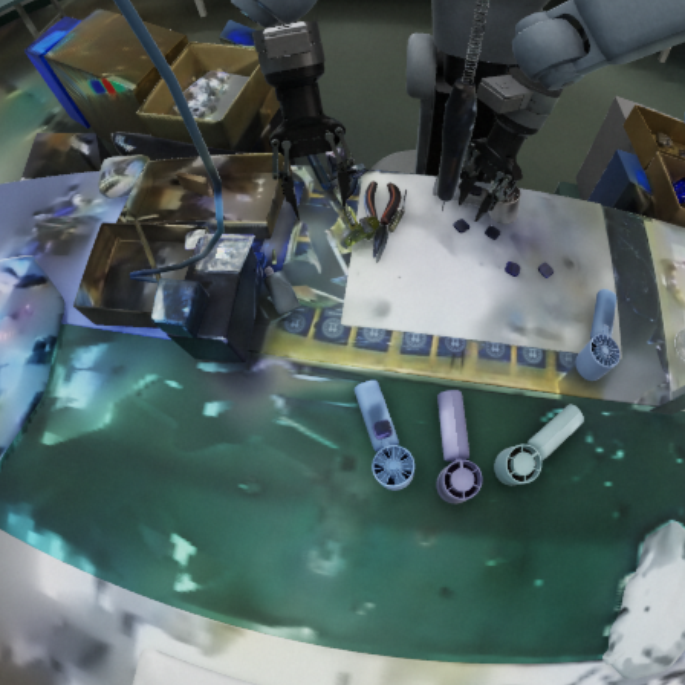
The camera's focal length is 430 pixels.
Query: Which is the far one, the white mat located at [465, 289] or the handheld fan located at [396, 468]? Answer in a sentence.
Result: The white mat is the more distant one.
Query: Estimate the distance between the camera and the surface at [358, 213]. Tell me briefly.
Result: 73.1 cm from the camera.
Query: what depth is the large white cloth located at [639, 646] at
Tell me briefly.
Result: 42.3 cm or so.
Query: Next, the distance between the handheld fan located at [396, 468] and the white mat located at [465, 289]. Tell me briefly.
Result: Roughly 30.7 cm in a straight line.
